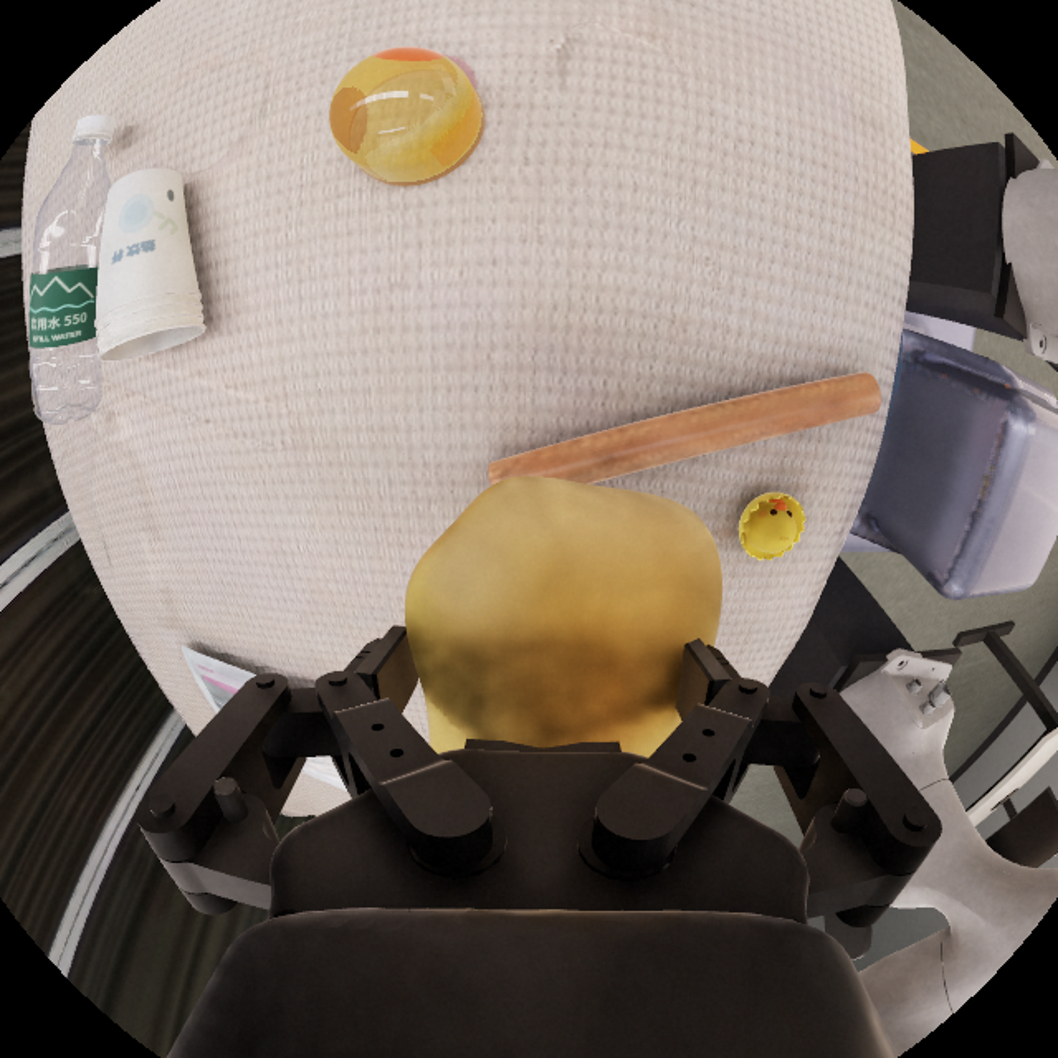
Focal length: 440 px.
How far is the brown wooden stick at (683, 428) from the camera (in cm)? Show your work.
True size ≈ 2.5 cm
Edge pixels: (679, 411), (690, 457)
Size in the image = √((690 − 679)² + (457 − 411)²) = 47 px
Depth = focal length × true size ÷ size in the image = 440 × 2.5 ÷ 47 = 23.4 cm
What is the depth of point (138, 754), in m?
0.556
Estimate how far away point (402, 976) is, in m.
0.017
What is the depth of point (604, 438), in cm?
22.5
